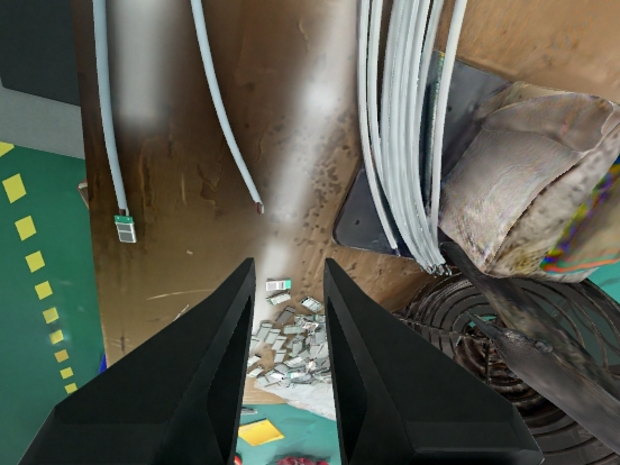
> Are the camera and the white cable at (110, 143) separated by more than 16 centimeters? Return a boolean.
false
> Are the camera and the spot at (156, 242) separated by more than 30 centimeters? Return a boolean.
false
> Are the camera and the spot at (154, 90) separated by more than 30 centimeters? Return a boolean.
false
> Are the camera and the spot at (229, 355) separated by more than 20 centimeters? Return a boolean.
false
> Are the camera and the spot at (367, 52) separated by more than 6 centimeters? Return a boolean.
true
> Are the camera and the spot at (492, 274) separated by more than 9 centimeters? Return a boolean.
true
